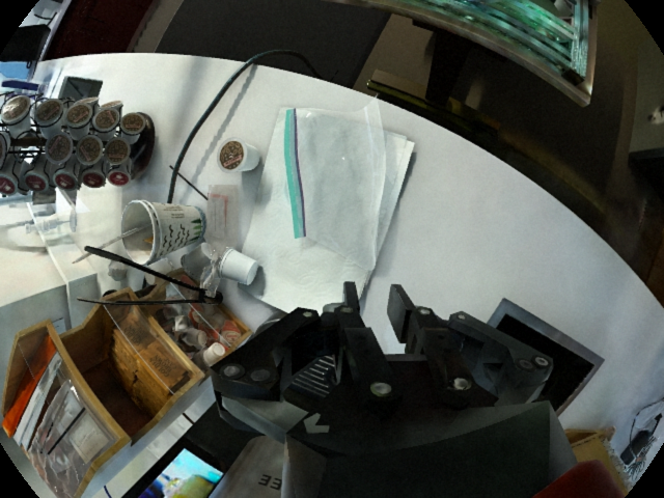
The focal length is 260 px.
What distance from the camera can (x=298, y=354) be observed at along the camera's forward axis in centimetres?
11.7

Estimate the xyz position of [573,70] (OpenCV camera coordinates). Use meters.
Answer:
(0.435, -0.322, 0.252)

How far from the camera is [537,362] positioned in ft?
0.251

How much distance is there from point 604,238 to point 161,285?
1.801m

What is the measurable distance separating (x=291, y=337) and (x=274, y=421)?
38mm

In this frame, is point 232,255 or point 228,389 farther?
point 232,255

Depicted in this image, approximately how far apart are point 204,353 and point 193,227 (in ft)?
0.665

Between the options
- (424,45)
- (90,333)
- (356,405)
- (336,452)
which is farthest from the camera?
(424,45)

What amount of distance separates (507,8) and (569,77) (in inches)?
6.91

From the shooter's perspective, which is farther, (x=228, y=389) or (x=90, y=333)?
(x=90, y=333)

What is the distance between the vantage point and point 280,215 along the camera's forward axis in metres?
0.357

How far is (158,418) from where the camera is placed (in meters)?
0.221

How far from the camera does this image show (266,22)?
1100mm

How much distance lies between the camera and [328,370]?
338mm

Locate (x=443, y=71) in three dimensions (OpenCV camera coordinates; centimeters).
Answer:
(33.6, -53.6, 62.3)

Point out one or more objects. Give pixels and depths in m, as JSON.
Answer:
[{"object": "white coffee pod", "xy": [243, 154], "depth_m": 0.310}, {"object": "black utensils", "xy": [91, 249], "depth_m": 0.230}, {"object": "zip bag", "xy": [348, 155], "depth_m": 0.317}, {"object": "patterned paper cup", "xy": [177, 220], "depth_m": 0.323}]

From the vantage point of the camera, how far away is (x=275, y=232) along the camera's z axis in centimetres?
36.4

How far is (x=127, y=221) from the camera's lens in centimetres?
30.0
